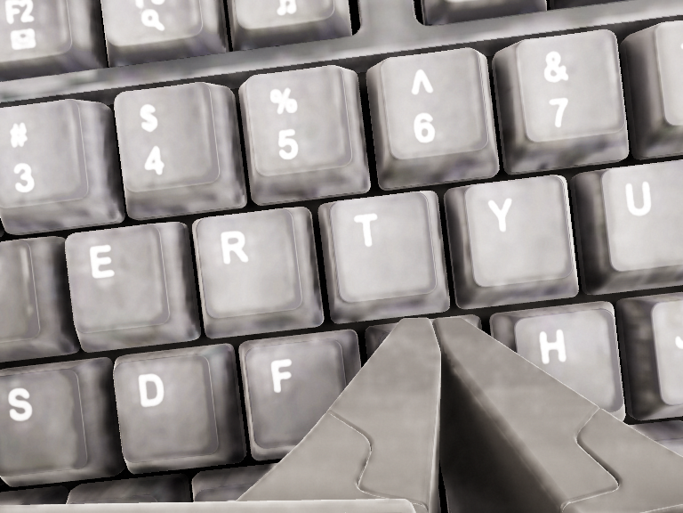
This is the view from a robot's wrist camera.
Question: Distance between the spot at (682, 370) and the spot at (518, 455) please
(in centimeters) No need to be exact.
Answer: About 5cm.

Question: Distance between the spot at (660, 285) and the spot at (210, 107) please
(in centimeters) No need to be exact.
Answer: About 7cm.

Question: Distance between the spot at (256, 129) and the spot at (208, 4) please
(in centimeters) No need to be exact.
Answer: About 2cm.

Question: what is distance of the spot at (682, 370) to the camera
(in centimeters) No need to be exact.
Answer: About 11cm.

Question: Range to the spot at (208, 4) (centimeters)? No need to be exact.
Answer: About 11cm.

Question: Relative to the spot at (518, 455), how far back does the spot at (210, 107) sit (centimeters)? No need to be exact.
Answer: About 4cm.

Question: What distance separates the spot at (445, 379) from the camera (centimeters)? No need to be exact.
Answer: About 9cm.

Question: Looking at this photo, what's the depth of the spot at (256, 129) (centimeters)? No need to be exact.
Answer: About 11cm.

